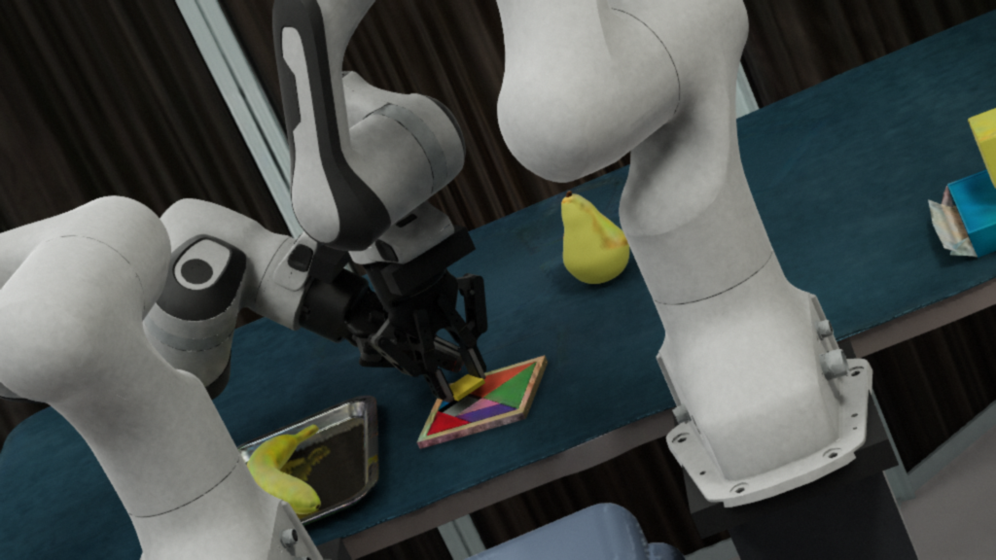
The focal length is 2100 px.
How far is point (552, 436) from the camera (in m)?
2.00
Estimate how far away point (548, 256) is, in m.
2.45
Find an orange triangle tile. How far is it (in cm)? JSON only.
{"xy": [483, 391], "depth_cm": 214.4}
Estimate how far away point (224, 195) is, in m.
2.88
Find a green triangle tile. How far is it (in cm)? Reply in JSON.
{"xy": [502, 396], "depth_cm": 211.3}
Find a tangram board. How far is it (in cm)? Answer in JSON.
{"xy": [472, 428], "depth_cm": 207.8}
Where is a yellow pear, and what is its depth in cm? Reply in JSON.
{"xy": [597, 263], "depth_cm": 226.7}
